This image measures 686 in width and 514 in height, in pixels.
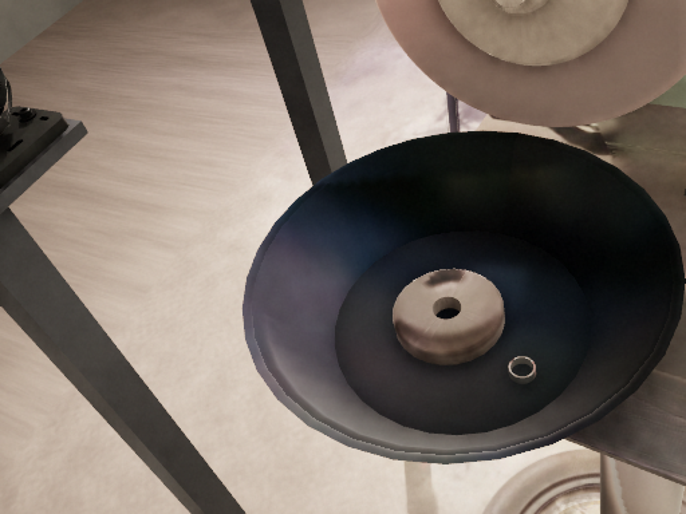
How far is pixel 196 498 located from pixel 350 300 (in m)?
0.572

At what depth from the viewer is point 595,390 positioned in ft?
0.862

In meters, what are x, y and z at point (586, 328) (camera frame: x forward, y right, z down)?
(0.313, 0.112, 0.033)

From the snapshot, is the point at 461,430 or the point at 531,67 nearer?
the point at 461,430

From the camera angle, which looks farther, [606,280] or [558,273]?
[558,273]

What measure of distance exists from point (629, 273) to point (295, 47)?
61.1cm

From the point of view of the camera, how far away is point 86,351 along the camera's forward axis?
628 mm

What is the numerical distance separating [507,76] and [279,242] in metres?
0.137

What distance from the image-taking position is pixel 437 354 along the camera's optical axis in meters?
0.312

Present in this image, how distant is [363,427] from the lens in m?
0.274

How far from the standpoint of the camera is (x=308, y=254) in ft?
1.157

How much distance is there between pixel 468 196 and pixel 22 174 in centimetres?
34.4

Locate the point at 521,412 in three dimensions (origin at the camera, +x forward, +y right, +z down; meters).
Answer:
(0.292, 0.077, 0.067)

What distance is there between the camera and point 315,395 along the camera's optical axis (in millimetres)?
289

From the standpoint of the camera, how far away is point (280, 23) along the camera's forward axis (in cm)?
80.0

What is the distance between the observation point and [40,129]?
535 millimetres

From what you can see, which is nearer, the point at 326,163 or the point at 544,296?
the point at 544,296
